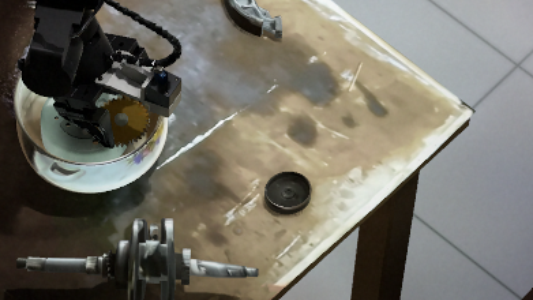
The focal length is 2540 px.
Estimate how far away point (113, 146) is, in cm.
291.2
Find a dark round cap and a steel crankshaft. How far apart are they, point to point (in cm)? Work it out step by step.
Dark round cap: at (285, 184), depth ≈ 295.1 cm
Steel crankshaft: at (135, 263), depth ≈ 280.2 cm
Difference in the image plane ≈ 19.0 cm
Depth difference = 295.1 - 280.2 = 14.9 cm
Total distance = sqrt(difference in the image plane^2 + depth difference^2) = sqrt(19.0^2 + 14.9^2) = 24.1 cm
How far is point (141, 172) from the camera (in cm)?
292.7
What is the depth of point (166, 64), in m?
2.791
